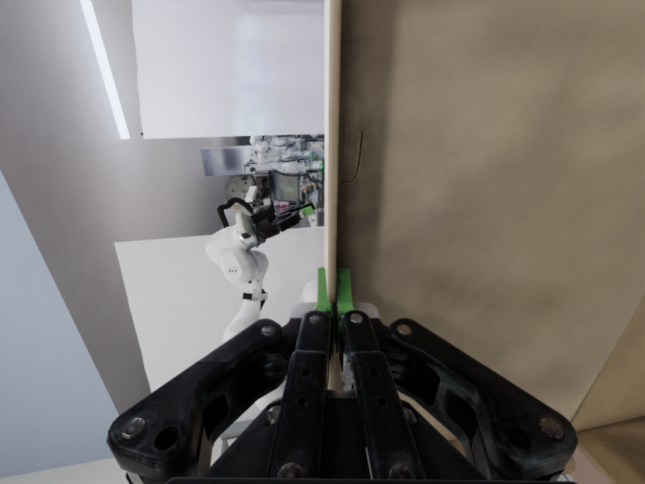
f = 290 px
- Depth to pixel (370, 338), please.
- Maybe 0.106 meters.
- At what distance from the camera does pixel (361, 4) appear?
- Close to 0.119 meters.
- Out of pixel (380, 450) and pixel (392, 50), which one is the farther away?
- The farther one is pixel (392, 50).
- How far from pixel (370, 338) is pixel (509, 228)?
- approx 0.117 meters
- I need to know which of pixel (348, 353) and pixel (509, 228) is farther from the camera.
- My answer is pixel (509, 228).
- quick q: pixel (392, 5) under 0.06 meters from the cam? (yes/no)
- no
